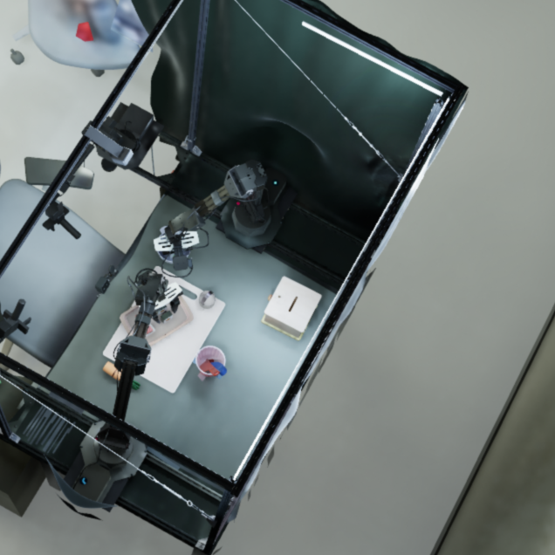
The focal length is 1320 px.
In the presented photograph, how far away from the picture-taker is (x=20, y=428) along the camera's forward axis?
4.352 metres

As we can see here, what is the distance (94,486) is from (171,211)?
1.010m

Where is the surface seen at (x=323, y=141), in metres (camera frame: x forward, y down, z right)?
(4.158, -0.426, 0.144)

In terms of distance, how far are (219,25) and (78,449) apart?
1467 mm

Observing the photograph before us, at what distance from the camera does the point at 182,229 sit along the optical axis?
4.331m

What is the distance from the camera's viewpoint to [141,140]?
4.681 metres

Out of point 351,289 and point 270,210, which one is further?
point 270,210

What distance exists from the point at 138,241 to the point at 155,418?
2.064 ft

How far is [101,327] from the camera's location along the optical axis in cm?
448.4

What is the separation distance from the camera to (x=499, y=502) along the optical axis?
14.296 ft

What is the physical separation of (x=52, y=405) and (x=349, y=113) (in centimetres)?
139.6

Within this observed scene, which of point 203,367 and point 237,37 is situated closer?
point 237,37

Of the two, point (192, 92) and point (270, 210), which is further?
point (270, 210)

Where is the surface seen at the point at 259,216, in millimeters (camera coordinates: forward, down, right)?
(4478, -205, -61)

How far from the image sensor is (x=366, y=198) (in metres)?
4.345

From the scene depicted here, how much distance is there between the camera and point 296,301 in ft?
14.662

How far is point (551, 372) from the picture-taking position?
4.742m
